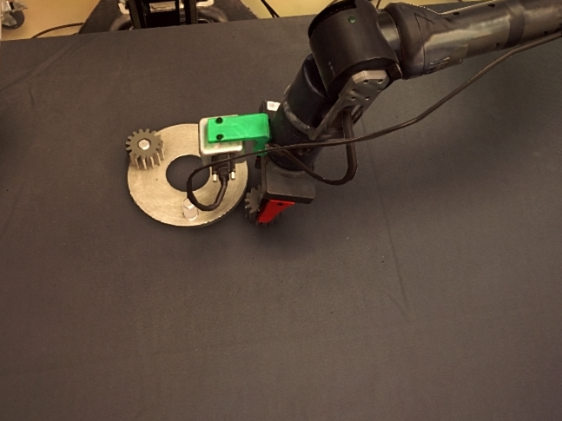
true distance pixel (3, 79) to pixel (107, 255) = 283 millimeters
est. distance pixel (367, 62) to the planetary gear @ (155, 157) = 348 millimeters
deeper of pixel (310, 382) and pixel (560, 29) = Pixel (310, 382)
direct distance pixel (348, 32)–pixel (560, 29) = 185 millimeters
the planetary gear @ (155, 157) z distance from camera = 847 millimeters
